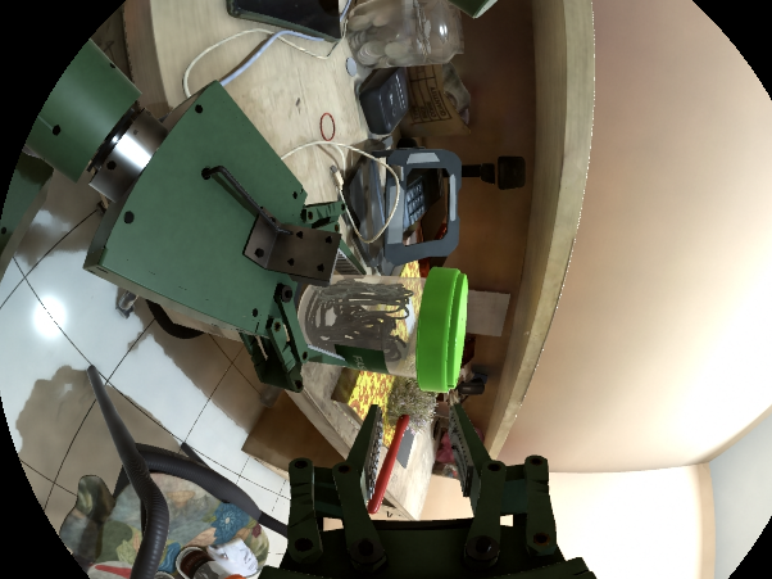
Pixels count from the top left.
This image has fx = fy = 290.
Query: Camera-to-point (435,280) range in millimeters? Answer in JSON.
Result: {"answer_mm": 224}
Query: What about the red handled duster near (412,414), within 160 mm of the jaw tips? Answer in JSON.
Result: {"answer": false}
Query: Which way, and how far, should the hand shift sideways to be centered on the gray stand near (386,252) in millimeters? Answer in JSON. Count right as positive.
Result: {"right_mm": -33}
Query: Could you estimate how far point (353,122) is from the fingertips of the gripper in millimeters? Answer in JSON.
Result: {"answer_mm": 340}
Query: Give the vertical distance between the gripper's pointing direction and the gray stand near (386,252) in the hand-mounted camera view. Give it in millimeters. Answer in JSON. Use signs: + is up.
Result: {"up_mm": 126}
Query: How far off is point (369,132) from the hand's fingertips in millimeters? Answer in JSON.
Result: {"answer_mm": 370}
